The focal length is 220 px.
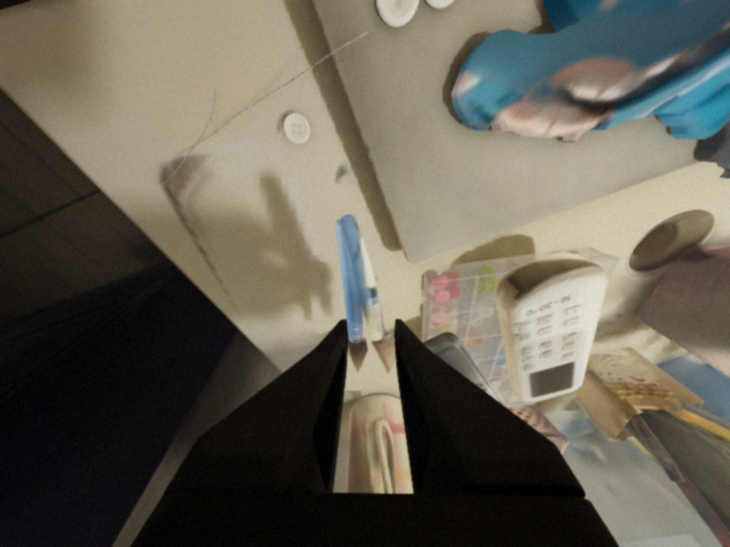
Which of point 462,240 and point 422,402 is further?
point 462,240

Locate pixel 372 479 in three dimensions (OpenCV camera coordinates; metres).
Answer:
(0.006, 0.177, 0.189)

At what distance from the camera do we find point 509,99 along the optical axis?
88 mm

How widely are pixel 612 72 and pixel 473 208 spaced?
6.4 cm

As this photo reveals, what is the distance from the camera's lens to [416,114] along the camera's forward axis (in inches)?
3.81

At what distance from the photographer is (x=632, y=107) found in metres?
0.092

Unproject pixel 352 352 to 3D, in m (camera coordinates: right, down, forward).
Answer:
(-0.007, 0.046, 0.126)

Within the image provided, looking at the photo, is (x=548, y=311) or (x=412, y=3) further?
(x=548, y=311)

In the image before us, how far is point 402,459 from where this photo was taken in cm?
20.1

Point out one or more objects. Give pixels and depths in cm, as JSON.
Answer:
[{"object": "grey upright tube", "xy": [702, 454], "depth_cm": 16.7}, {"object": "single white button", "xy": [294, 124], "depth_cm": 11.1}, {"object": "white air conditioner remote", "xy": [542, 307], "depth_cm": 13.0}]

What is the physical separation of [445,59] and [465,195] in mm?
57

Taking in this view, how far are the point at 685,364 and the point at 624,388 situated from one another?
4.42 inches

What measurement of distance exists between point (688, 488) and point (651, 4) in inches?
11.90

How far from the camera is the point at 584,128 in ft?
0.313

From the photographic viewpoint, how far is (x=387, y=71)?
0.089 meters

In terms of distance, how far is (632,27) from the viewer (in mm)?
75

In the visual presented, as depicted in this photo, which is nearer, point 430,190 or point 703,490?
point 430,190

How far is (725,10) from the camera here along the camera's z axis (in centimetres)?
7.4
